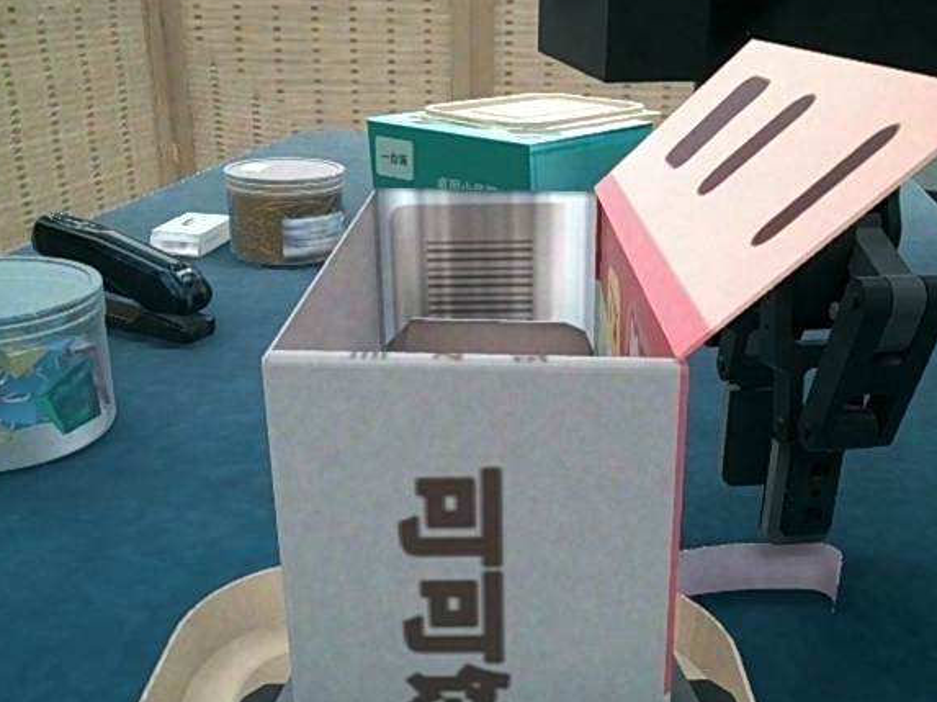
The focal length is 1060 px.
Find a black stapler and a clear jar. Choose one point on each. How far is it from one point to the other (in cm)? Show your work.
Black stapler: at (177, 319), depth: about 59.3 cm
Clear jar: at (313, 238), depth: about 74.0 cm
Gap across the image: about 8.9 cm
Depth gap = 74.0 - 59.3 = 14.7 cm
Straight-line distance = sqrt(gap across the image^2 + depth gap^2) = sqrt(8.9^2 + 14.7^2) = 17.2 cm
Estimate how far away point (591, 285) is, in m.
0.204
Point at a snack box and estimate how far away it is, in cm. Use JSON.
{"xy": [538, 442], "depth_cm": 10.8}
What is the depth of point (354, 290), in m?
0.172
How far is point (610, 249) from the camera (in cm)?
18.2
